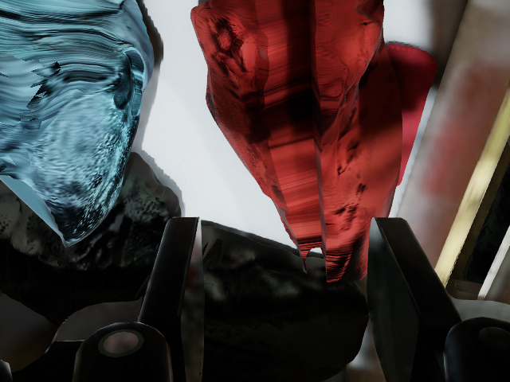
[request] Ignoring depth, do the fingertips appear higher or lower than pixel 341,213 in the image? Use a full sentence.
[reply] In the image, the fingertips appear lower than pixel 341,213.
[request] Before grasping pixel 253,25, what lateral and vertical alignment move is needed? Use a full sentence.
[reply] Along its own axes, the gripper should go toward pixel 253,25 by 0.8 cm left and 2.0 cm up.
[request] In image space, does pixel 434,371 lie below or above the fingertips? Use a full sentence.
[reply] In the image, pixel 434,371 is below the fingertips.
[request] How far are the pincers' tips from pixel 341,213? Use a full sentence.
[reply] The separation between the fingertips and pixel 341,213 measures 31.7 cm.
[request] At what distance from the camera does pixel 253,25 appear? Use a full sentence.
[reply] In this image, the depth of pixel 253,25 is roughly 37.4 cm.
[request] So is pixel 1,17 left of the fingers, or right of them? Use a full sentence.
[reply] Compared with the jaws, pixel 1,17 is off to the left.
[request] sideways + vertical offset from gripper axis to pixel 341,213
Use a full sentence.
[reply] In the gripper frame, pointing the fingers straight at pixel 341,213 calls for a shift of 6.0 cm right and 12.1 cm down.
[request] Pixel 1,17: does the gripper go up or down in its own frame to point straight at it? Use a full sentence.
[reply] In the gripper's own frame, the vertical direction toward pixel 1,17 is up.
